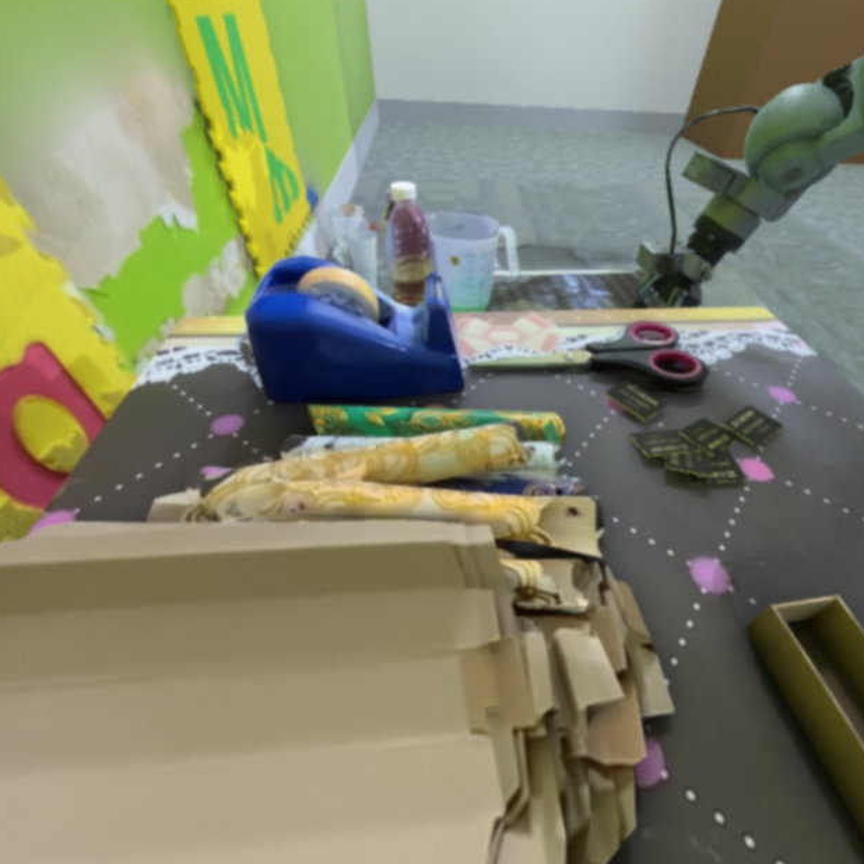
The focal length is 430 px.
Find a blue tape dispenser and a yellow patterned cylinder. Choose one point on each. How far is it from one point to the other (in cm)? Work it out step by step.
Blue tape dispenser: pixel (394, 357), depth: about 20.2 cm
Yellow patterned cylinder: pixel (585, 530), depth: about 14.5 cm
Difference in the image plane: about 10.3 cm
Depth difference = 20.2 - 14.5 = 5.7 cm
Distance = sqrt(difference in the image plane^2 + depth difference^2) = sqrt(10.3^2 + 5.7^2) = 11.8 cm
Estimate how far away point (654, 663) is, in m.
0.132
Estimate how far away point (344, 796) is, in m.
0.092
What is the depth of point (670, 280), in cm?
61.3
